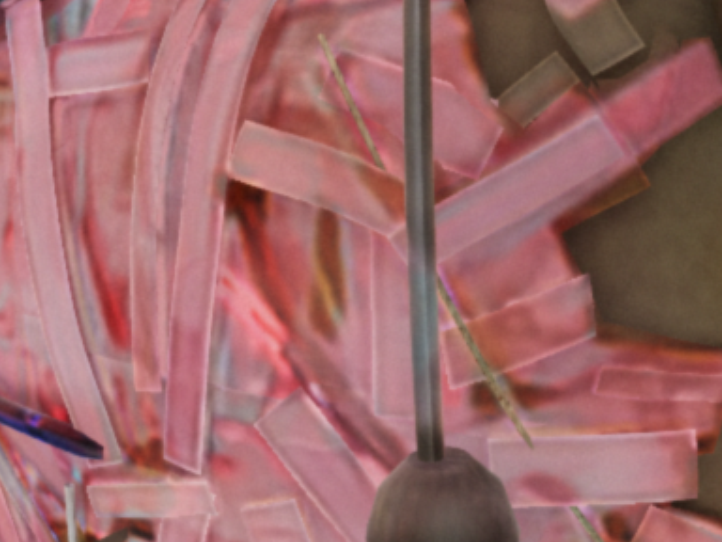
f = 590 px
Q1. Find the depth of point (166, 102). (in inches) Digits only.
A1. 6.0

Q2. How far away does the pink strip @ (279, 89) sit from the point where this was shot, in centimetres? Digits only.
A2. 15.0

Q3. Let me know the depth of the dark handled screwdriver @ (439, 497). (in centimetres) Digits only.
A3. 6.5

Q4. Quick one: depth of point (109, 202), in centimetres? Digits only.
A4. 16.1

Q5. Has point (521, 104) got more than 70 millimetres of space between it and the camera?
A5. Yes.

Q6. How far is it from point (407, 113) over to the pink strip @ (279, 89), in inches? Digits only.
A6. 3.6

